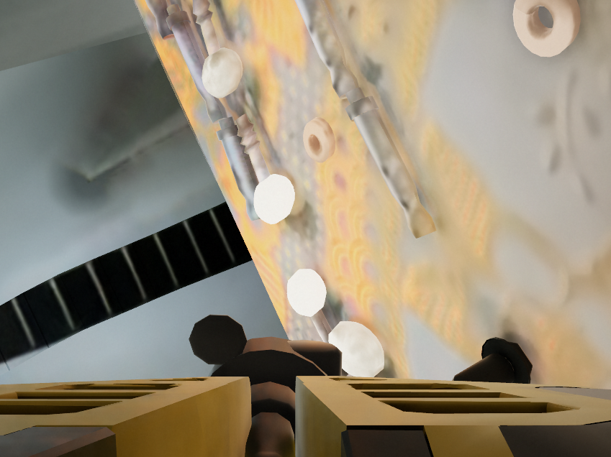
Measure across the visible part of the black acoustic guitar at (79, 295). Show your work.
True size: about 4.7 cm
Edges: (68, 270), (93, 325)
Apparent size = sqrt((93 - 68)^2 + (325 - 270)^2) = 60 px
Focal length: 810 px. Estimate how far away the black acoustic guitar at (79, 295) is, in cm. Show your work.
Depth = focal length * true size / apparent size = 810 * 4.7 / 60 = 63.5 cm
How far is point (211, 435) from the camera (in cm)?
6.7
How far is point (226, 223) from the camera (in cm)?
64.6
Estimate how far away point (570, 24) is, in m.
0.133
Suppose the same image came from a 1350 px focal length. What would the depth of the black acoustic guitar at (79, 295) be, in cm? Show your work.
Depth = focal length * true size / apparent size = 1350 * 4.7 / 60 = 105.8 cm
